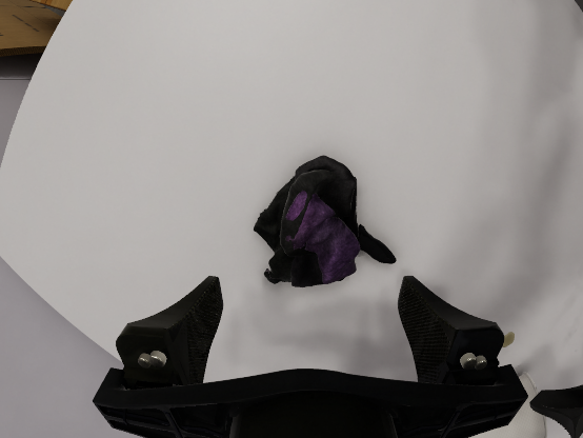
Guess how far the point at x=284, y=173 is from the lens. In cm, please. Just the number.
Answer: 22.9
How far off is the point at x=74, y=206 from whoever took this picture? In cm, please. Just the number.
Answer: 24.4
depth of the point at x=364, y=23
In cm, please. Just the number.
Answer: 19.3
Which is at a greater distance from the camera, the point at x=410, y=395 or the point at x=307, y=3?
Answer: point at x=307, y=3
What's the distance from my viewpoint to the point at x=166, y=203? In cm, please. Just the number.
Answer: 23.9
